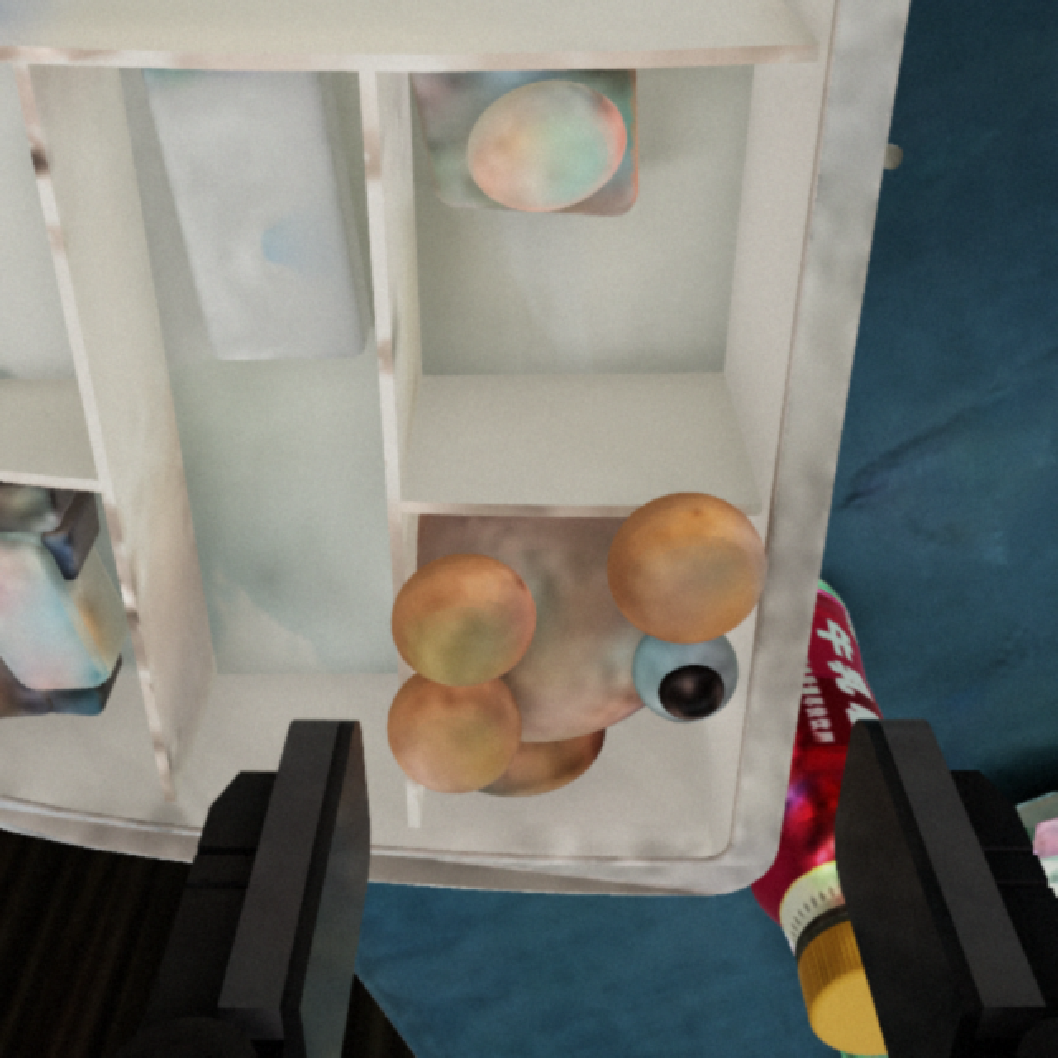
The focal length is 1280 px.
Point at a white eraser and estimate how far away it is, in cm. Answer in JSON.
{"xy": [281, 252], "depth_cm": 17.1}
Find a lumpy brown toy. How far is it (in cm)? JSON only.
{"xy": [581, 637], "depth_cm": 17.2}
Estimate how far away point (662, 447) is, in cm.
17.5
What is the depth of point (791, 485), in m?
0.155
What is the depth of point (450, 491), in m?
0.165
